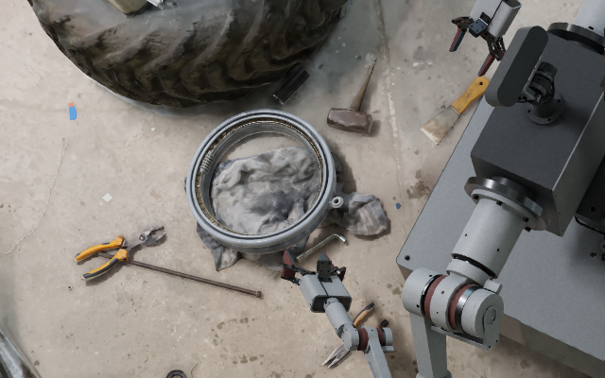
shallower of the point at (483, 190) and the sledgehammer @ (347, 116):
The point at (483, 190)
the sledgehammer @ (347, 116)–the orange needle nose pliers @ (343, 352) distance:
0.5 meters
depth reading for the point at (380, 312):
4.4 meters
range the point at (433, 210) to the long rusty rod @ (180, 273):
0.7 meters
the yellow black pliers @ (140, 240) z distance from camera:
4.5 meters
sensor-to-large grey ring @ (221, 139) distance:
4.6 meters
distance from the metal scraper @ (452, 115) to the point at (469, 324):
1.1 meters
